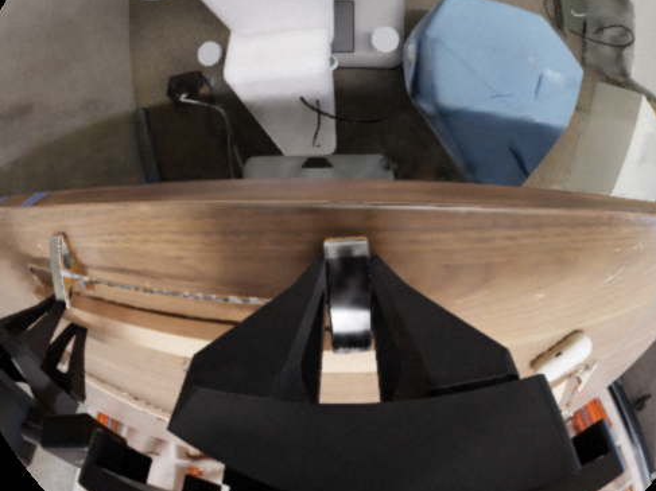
- the spot at pixel (x=295, y=6) lateral displacement from the jaws (mm; count right as positive): -74
- forward TCP travel left to the spot at pixel (x=295, y=6) (mm): 362
- gripper move toward the spot at pixel (x=158, y=303) (mm; count right and up and forward as positive): -120, -42, +6
- Up or down in image to aim the fingers at the spot at pixel (x=295, y=6): up
